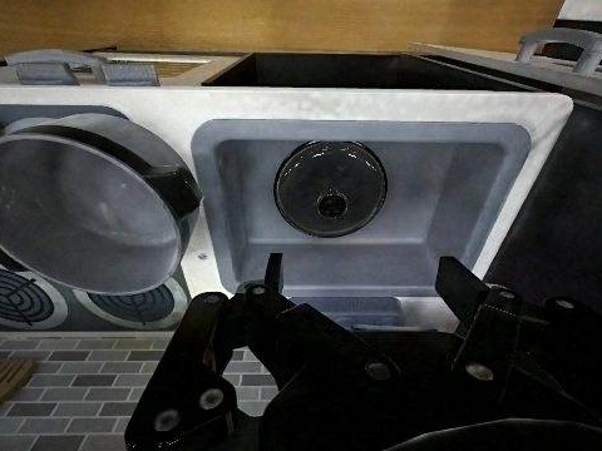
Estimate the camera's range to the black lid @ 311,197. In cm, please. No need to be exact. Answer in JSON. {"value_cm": 30}
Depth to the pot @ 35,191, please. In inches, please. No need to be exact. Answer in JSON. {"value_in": 8}
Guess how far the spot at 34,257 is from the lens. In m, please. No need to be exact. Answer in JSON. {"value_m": 0.21}
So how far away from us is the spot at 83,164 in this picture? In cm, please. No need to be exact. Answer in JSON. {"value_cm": 22}
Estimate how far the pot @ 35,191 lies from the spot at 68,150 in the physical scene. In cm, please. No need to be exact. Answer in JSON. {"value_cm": 4}
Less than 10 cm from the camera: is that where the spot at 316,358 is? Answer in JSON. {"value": true}
